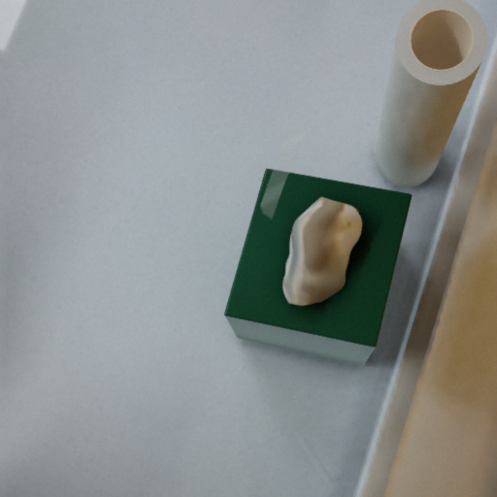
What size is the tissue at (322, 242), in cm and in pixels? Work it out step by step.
Real size ≈ 7.3 cm
Opposite edges: (305, 304), (335, 200)
Size in pixels = sqrt((335 - 305)^2 + (304 - 200)^2) = 108 px
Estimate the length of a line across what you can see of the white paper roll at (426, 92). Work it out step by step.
Real size ≈ 5.4 cm
Opposite edges: (386, 84), (464, 100)
Size in pixels = sqrt((464 - 386)^2 + (100 - 84)^2) = 80 px
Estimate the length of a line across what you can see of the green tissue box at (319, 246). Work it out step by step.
Real size ≈ 10.7 cm
Opposite edges: (249, 226), (394, 268)
Size in pixels = sqrt((394 - 249)^2 + (268 - 226)^2) = 151 px
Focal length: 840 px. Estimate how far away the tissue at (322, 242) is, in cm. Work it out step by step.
Depth = focal length * real size / size in pixels = 840 * 7.3 / 108 = 56.8 cm
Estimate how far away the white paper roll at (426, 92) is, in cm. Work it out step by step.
Depth = focal length * real size / size in pixels = 840 * 5.4 / 80 = 56.7 cm
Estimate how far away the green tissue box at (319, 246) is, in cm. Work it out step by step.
Depth = focal length * real size / size in pixels = 840 * 10.7 / 151 = 59.5 cm
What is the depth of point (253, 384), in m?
0.69
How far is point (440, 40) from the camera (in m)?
0.56
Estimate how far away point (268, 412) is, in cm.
68.0
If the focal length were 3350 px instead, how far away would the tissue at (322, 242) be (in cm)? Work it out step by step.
Depth = focal length * real size / size in pixels = 3350 * 7.3 / 108 = 226.4 cm
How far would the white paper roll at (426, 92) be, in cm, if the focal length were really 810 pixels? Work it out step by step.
Depth = focal length * real size / size in pixels = 810 * 5.4 / 80 = 54.7 cm
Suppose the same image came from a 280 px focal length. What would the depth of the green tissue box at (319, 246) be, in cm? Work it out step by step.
Depth = focal length * real size / size in pixels = 280 * 10.7 / 151 = 19.8 cm
